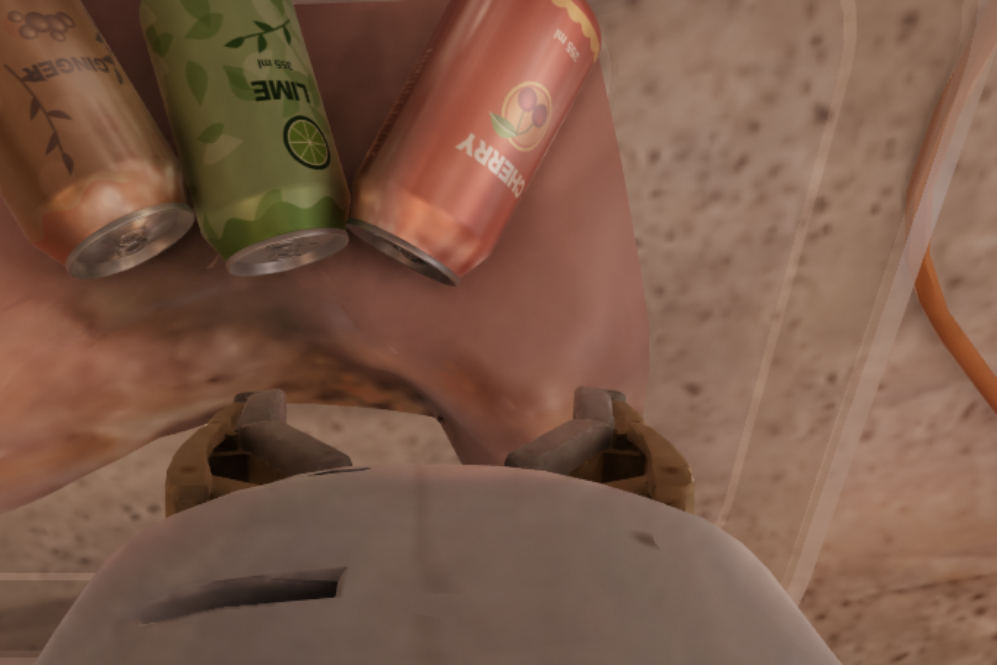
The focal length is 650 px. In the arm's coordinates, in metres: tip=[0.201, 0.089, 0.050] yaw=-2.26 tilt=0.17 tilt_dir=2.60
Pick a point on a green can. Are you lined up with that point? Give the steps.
Green can: pixel (227, 3)
Going straight down, the gripper lands at: (418, 307)
Offset right in the picture ≈ -0.075 m
Offset up in the picture ≈ 0.126 m
Picture right, in the arm's axes = (cos(yaw), sin(yaw)) = (cos(-2.26), sin(-2.26)) = (-0.636, -0.772)
Picture up, in the arm's axes = (-sin(yaw), cos(yaw)) = (0.772, -0.636)
Move = offset right × picture right + offset up × picture up = -0.075 × (-0.636, -0.772) + 0.126 × (0.772, -0.636) = (0.145, -0.022) m
New position = tip + move = (0.201, 0.089) + (0.145, -0.022) = (0.346, 0.067) m
Length of the move = √(0.145² + (-0.022)²) = 0.147 m
Lined up (within 0.02 m)? 0.147 ≥ 0.02, so no
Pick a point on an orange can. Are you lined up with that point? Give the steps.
Orange can: pixel (24, 101)
Going straight down, the gripper lands at: (418, 307)
Offset right in the picture ≈ -0.141 m
Offset up in the picture ≈ 0.092 m
Picture right, in the arm's axes = (cos(yaw), sin(yaw)) = (cos(-2.26), sin(-2.26)) = (-0.636, -0.772)
Picture up, in the arm's axes = (-sin(yaw), cos(yaw)) = (0.772, -0.636)
Move = offset right × picture right + offset up × picture up = -0.141 × (-0.636, -0.772) + 0.092 × (0.772, -0.636) = (0.161, 0.050) m
New position = tip + move = (0.201, 0.089) + (0.161, 0.050) = (0.362, 0.139) m
Length of the move = √(0.161² + 0.050²) = 0.169 m
Lined up (within 0.02 m)? 0.169 ≥ 0.02, so no
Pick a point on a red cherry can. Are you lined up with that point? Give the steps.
Red cherry can: pixel (468, 136)
Going straight down, the gripper lands at: (418, 307)
Offset right in the picture ≈ 0.017 m
Offset up in the picture ≈ 0.080 m
Picture right, in the arm's axes = (cos(yaw), sin(yaw)) = (cos(-2.26), sin(-2.26)) = (-0.636, -0.772)
Picture up, in the arm's axes = (-sin(yaw), cos(yaw)) = (0.772, -0.636)
Move = offset right × picture right + offset up × picture up = 0.017 × (-0.636, -0.772) + 0.080 × (0.772, -0.636) = (0.051, -0.064) m
New position = tip + move = (0.201, 0.089) + (0.051, -0.064) = (0.252, 0.025) m
Length of the move = √(0.051² + (-0.064)²) = 0.082 m
Lined up (within 0.02 m)? 0.082 ≥ 0.02, so no
